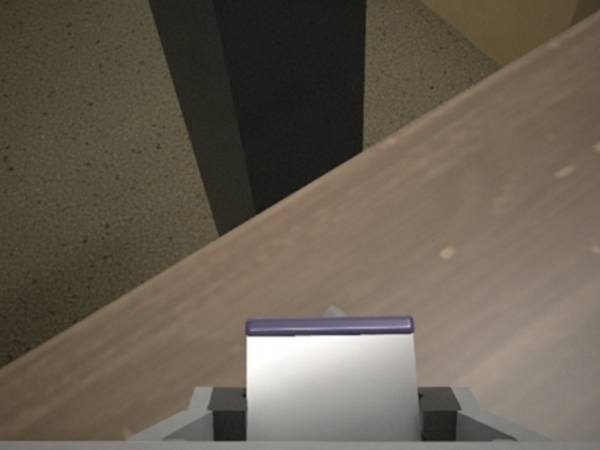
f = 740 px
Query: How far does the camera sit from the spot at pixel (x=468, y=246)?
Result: About 31.6 cm.
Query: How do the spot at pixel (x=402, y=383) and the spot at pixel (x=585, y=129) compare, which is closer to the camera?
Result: The spot at pixel (x=402, y=383).
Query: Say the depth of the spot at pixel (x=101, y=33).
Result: About 170.7 cm.
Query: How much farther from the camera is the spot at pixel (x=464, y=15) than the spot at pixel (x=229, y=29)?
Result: About 104.0 cm.
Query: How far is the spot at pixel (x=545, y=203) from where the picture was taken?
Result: About 32.5 cm.
